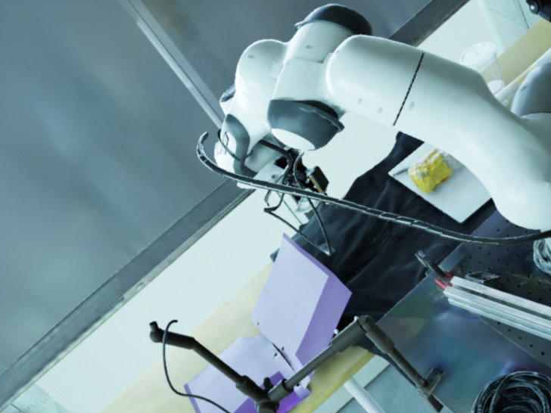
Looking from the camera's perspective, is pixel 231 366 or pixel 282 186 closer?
pixel 282 186

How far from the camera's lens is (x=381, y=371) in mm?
2329

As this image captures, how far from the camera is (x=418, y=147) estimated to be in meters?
1.851

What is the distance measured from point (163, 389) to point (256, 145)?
72.2 cm

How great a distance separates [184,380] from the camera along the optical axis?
1747 millimetres

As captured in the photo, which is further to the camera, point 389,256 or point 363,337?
point 389,256

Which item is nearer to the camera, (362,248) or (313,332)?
(313,332)

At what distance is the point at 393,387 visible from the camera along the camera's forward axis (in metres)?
2.276

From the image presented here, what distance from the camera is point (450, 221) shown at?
63.85 inches

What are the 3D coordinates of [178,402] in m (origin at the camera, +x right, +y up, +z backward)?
(-0.229, -0.463, -1.708)

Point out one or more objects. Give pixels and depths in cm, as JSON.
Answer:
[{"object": "cable coil", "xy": [485, 402], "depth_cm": 114.8}]

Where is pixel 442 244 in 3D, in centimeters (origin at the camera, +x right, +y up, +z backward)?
(36.2, -8.3, -156.4)

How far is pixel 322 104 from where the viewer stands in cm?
98.4

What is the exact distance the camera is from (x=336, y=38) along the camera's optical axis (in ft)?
3.312

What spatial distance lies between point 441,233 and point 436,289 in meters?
0.459

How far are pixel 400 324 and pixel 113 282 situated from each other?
2.475 ft

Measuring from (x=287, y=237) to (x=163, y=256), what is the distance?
0.349m

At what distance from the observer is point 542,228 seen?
2.940 feet
